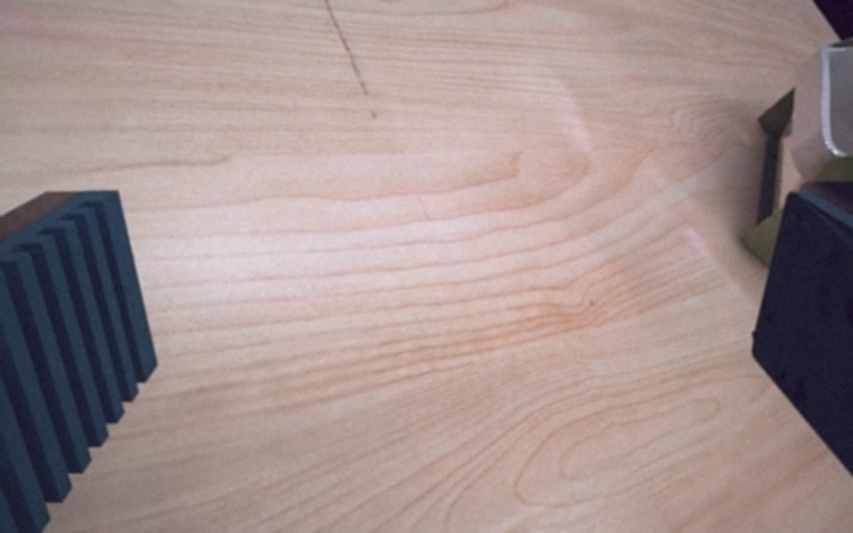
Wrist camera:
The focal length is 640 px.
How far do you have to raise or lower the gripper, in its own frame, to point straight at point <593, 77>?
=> The TCP, moving up or down in the gripper frame to center on point <593, 77>, needs to go 1.9 centimeters down.
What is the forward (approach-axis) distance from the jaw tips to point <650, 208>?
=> About 23.7 centimeters, forward only.
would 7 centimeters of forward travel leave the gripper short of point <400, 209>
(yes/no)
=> yes
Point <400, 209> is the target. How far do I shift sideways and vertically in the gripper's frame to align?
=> In the tool frame, pointing the fingers straight at point <400, 209> calls for a shift of 1.3 centimeters to the left and 4.5 centimeters down.
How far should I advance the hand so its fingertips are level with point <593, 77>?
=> Around 29.9 centimeters forward.
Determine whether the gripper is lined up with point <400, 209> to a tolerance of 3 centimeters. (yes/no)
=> no
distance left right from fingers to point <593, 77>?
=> 8.9 centimeters to the right or so.
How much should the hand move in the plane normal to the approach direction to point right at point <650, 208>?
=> To center point <650, 208> on the tool axis, the gripper moves 11.0 centimeters to the right and 7.5 centimeters down.
